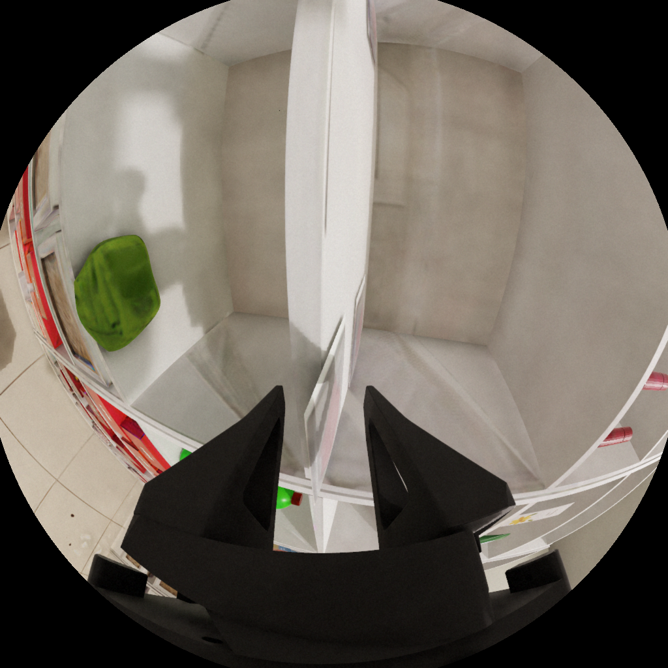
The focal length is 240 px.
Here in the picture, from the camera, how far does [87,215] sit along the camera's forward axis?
0.127 meters

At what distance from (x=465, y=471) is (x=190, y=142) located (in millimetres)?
428

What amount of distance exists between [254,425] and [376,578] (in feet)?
0.179

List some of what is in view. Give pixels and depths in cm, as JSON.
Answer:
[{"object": "green cloth", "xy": [118, 310], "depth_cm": 17.0}, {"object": "window gift box", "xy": [62, 314], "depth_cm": 20.3}]

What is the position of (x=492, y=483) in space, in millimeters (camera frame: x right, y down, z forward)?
(35, 33, 38)

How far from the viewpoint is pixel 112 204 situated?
15.2 centimetres

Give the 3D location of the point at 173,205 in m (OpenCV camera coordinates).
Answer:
(-0.217, -0.174, 0.243)

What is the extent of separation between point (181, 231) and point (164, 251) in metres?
0.044

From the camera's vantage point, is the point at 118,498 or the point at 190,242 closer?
the point at 190,242

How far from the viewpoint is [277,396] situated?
0.303 feet

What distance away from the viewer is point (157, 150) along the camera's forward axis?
0.589ft

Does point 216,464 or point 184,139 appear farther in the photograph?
point 184,139

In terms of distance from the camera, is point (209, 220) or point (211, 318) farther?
point (211, 318)

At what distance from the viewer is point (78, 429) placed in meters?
0.546

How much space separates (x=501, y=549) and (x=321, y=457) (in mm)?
707

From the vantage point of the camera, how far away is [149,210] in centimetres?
20.7

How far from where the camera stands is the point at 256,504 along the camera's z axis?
7.4 cm

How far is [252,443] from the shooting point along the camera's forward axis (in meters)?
0.060
